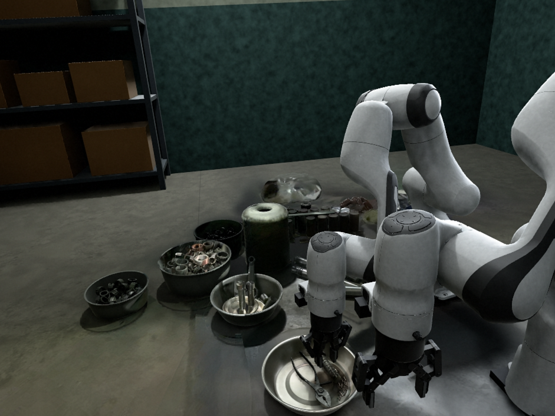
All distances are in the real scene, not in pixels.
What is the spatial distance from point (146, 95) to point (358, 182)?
1.742 meters

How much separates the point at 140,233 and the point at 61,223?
52.1 cm

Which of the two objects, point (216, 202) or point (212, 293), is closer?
point (212, 293)

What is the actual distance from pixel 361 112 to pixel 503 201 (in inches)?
56.85

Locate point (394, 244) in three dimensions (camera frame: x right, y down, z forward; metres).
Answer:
(0.157, 0.048, 0.498)

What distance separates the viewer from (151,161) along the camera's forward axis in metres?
2.369

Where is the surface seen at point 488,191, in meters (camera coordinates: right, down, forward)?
(1.161, -0.089, 2.064)

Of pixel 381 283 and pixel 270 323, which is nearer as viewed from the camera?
pixel 381 283

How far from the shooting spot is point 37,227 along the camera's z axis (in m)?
1.927

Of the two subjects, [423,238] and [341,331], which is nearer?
[423,238]

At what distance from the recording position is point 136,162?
7.726 feet

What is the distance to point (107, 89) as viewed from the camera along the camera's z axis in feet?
7.145

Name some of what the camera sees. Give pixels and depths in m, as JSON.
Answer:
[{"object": "grey metal pliers", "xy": [318, 392], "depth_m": 0.858}, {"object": "large cylinder roll", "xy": [258, 219], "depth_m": 1.319}, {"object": "plastic bag", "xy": [307, 185], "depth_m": 2.042}, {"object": "dark pan", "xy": [135, 300], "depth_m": 1.183}]

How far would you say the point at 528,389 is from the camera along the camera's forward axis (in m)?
0.787

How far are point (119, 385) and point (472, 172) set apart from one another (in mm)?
2316

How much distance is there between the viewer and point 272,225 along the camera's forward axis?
1324 mm

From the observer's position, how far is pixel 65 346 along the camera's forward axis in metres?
1.070

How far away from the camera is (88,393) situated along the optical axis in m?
0.910
